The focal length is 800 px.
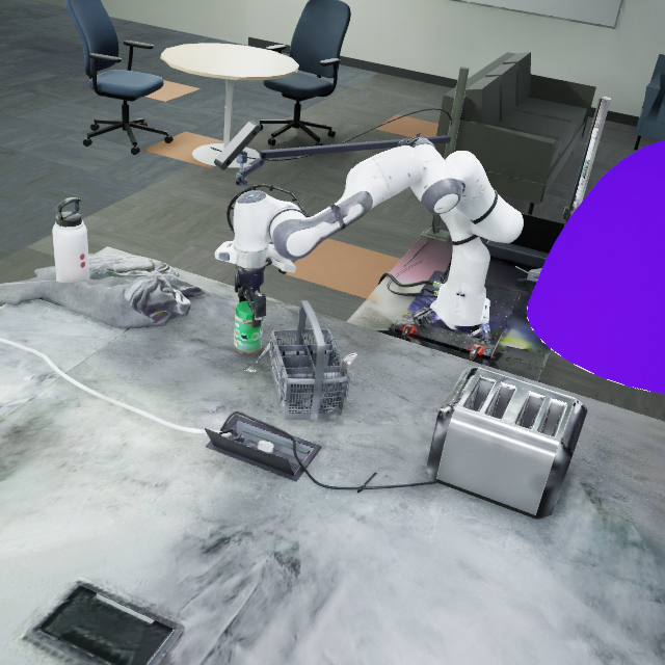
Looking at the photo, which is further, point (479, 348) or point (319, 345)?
point (479, 348)

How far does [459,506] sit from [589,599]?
31.6cm

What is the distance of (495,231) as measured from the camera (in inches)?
88.59

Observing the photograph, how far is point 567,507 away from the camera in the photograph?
5.730 feet

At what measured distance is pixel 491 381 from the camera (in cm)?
180.6

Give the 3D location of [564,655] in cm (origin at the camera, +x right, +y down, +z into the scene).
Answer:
(41.0, 56.9, 141.4)

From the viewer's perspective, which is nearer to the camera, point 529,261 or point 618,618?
point 618,618

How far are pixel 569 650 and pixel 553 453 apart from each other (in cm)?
37.8

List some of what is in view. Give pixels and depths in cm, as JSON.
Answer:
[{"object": "grey cutlery basket", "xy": [306, 380], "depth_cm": 184.9}, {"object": "white water bottle", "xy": [75, 256], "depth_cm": 222.3}, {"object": "grey cloth", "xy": [155, 289], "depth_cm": 223.0}, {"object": "black power cord", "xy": [241, 440], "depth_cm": 183.8}, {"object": "peanut butter jar", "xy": [246, 336], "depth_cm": 209.5}]

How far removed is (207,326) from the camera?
7.322 feet

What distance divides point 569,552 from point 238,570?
0.672 meters

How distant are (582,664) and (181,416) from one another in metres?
1.000

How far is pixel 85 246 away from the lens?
2.240 m

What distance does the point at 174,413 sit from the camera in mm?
1886

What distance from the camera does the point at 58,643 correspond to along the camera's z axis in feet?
4.347

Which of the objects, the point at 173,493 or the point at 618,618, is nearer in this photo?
the point at 618,618

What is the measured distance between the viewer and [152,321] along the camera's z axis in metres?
2.194

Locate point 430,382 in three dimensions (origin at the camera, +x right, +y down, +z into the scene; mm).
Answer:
(258, 132, 2108)
